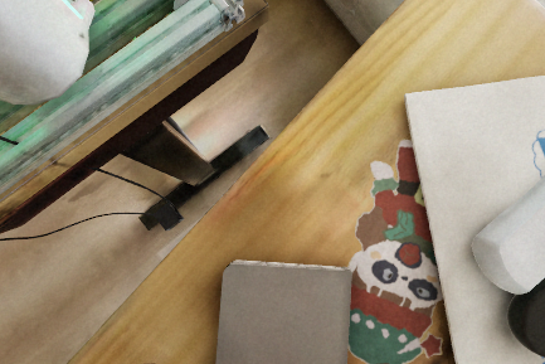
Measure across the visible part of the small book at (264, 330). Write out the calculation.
Physical span ≈ 7.0 cm
Edge pixels: (217, 328), (348, 336)
Span in pixels = √((348 − 217)² + (336 − 328)²) = 131 px
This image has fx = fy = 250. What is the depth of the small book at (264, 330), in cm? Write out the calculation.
Depth = focal length × physical span / span in pixels = 250 × 7.0 / 131 = 13.4 cm
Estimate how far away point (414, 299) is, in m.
0.154
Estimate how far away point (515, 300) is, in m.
0.141
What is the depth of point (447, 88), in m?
0.156
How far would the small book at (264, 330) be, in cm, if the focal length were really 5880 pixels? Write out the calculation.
Depth = focal length × physical span / span in pixels = 5880 × 7.0 / 131 = 314.2 cm
